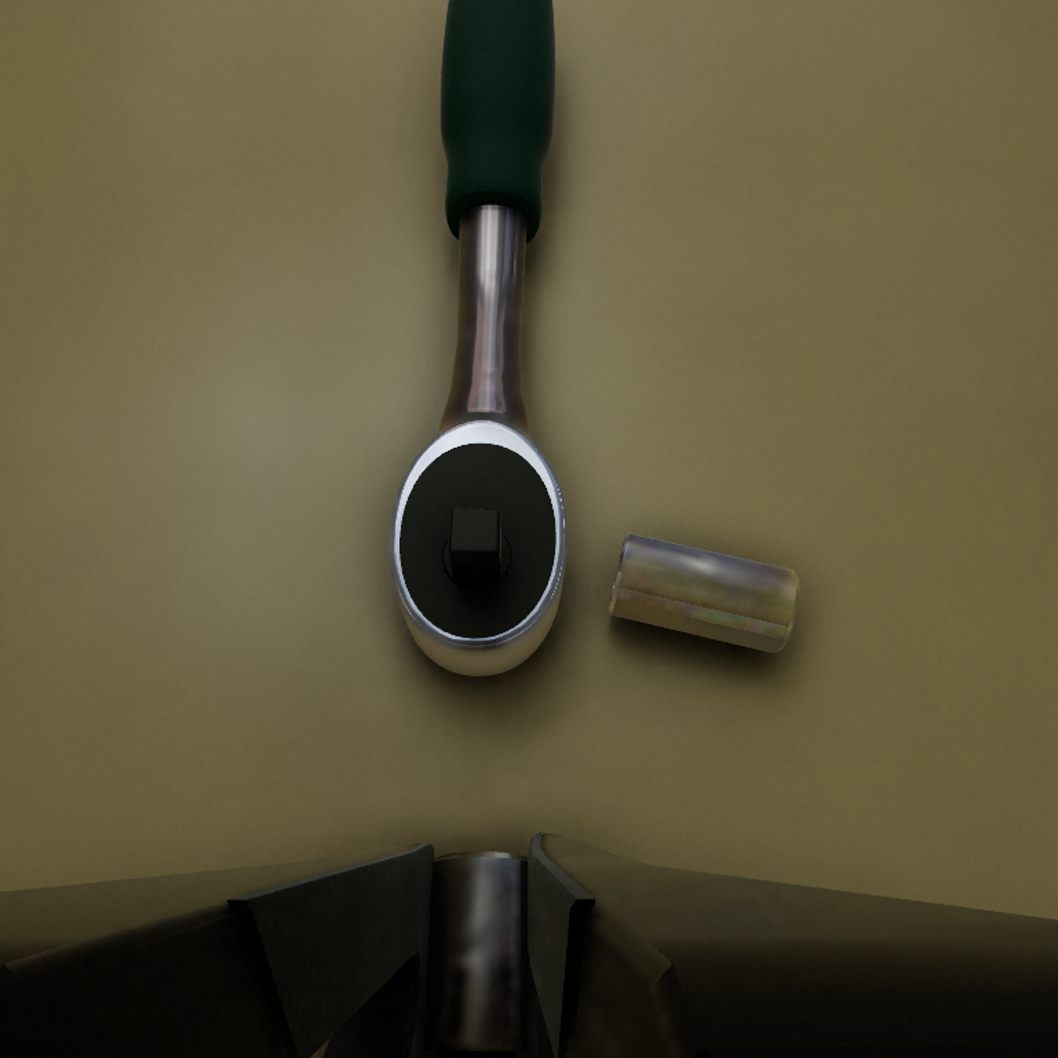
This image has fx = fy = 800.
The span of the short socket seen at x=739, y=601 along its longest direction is 2.4 centimeters.
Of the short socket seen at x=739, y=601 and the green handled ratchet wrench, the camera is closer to the short socket.
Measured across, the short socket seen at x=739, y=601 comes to 1.1 centimeters.
